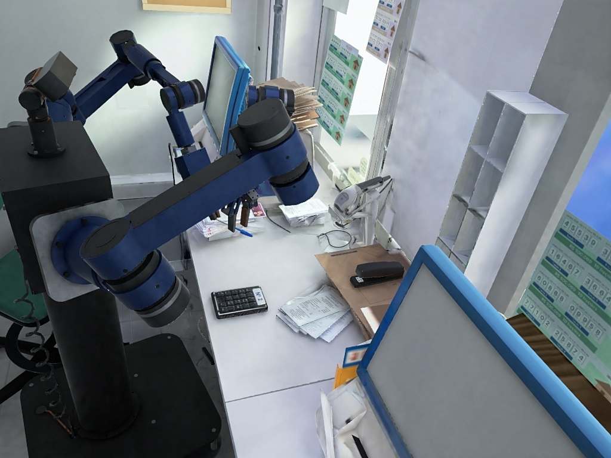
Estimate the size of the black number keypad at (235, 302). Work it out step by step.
Actual size ≈ 14.1 cm
Opposite edges: (213, 306), (264, 297)
Size in the image = √((264 − 213)² + (306 − 297)²) = 52 px
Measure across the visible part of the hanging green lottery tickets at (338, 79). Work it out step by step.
Actual size ≈ 34.4 cm
Opposite edges: (326, 131), (348, 43)
Size in the image = √((348 − 326)² + (131 − 43)²) = 91 px
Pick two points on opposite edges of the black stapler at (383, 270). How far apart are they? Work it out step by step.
Actual size ≈ 15.4 cm
Opposite edges: (350, 277), (403, 267)
Size in the image = √((403 − 350)² + (277 − 267)²) = 54 px
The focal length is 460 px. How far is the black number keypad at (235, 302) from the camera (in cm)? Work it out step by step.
Distance = focal length × actual size / size in the image = 460 × 14.1 / 52 = 124.7 cm
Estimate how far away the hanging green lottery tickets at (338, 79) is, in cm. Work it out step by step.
Distance = focal length × actual size / size in the image = 460 × 34.4 / 91 = 173.9 cm
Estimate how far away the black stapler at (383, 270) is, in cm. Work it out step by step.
Distance = focal length × actual size / size in the image = 460 × 15.4 / 54 = 131.2 cm
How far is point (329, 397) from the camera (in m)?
0.818
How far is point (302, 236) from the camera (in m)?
1.544
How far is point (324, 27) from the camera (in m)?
1.781
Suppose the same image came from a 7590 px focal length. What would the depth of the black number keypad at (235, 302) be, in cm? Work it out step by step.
Distance = focal length × actual size / size in the image = 7590 × 14.1 / 52 = 2058.1 cm
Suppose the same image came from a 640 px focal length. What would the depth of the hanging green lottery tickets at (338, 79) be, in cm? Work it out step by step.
Distance = focal length × actual size / size in the image = 640 × 34.4 / 91 = 241.9 cm
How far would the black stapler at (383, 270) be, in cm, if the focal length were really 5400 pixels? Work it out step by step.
Distance = focal length × actual size / size in the image = 5400 × 15.4 / 54 = 1540.0 cm
